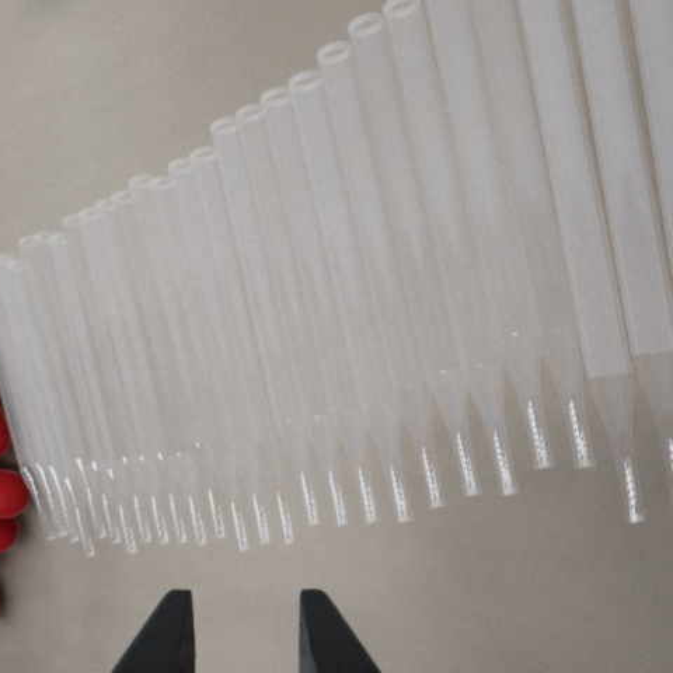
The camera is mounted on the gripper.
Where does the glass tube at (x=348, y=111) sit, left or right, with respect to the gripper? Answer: Right
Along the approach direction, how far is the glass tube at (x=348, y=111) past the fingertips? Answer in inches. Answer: 3 in
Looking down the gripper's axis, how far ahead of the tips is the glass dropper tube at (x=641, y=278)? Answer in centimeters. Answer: 4 cm
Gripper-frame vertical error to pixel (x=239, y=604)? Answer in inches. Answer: Down 3 in
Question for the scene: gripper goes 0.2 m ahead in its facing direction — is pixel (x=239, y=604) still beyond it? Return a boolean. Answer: False
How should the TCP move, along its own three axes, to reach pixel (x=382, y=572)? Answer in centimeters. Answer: Right 3 cm; down 4 cm; forward 5 cm
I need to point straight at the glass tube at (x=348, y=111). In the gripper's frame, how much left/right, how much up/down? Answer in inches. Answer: Right 1 in; up 2 in
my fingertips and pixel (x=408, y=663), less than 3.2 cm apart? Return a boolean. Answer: False
